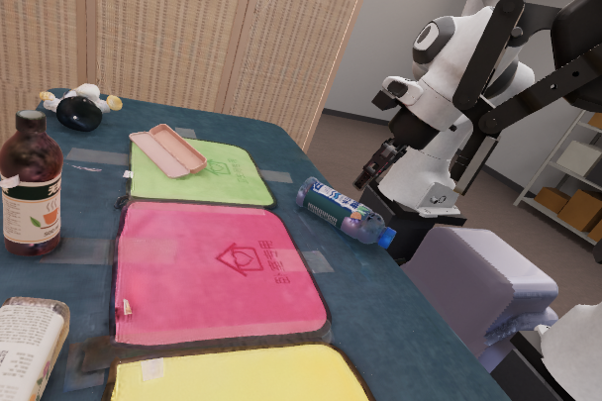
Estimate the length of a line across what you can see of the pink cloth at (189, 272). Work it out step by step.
Real span: about 32.0 cm
Edges: (111, 272), (318, 272)
Span in the image = 318 - 111 = 207 px
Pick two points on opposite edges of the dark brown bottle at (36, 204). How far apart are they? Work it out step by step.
Real span: about 17.5 cm
Edges: (2, 145), (71, 264)
Span in the image = sqrt((71 - 2)^2 + (264 - 145)^2) = 138 px
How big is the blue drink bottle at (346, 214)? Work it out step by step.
Real span: about 18.4 cm
Edges: (301, 187), (382, 235)
Span in the image = sqrt((382 - 301)^2 + (235 - 187)^2) = 94 px
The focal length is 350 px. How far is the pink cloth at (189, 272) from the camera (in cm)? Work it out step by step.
Distance from the camera = focal length * real span / span in the image = 350 * 32.0 / 207 = 54.1 cm
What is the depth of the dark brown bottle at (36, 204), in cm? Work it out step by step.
Distance from the camera = focal length * real span / span in the image = 350 * 17.5 / 138 = 44.4 cm
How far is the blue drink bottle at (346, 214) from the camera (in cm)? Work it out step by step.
Distance from the camera = focal length * real span / span in the image = 350 * 18.4 / 94 = 68.5 cm
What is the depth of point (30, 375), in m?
0.288
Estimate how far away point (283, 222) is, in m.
0.684
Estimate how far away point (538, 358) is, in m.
0.533
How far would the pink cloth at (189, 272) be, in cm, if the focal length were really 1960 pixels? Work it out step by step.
Distance from the camera = focal length * real span / span in the image = 1960 * 32.0 / 207 = 303.0 cm
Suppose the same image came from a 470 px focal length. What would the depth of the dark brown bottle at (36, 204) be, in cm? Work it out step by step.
Distance from the camera = focal length * real span / span in the image = 470 * 17.5 / 138 = 59.6 cm
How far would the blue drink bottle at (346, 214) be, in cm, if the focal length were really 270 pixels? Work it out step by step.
Distance from the camera = focal length * real span / span in the image = 270 * 18.4 / 94 = 52.9 cm
